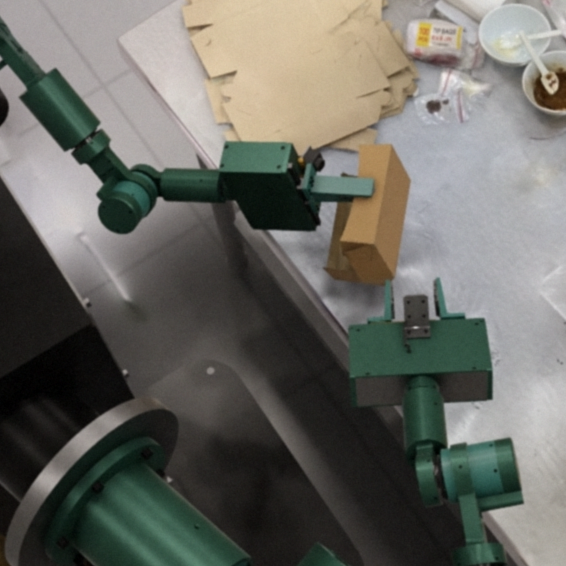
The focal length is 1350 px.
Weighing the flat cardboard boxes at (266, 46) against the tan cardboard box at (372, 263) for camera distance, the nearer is the tan cardboard box.
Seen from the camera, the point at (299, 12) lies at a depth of 2.0 meters.
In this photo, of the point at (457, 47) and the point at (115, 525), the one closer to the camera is the point at (115, 525).
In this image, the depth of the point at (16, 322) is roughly 1.0 meters.
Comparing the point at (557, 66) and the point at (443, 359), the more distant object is the point at (557, 66).
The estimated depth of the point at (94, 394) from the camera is 1.1 meters.
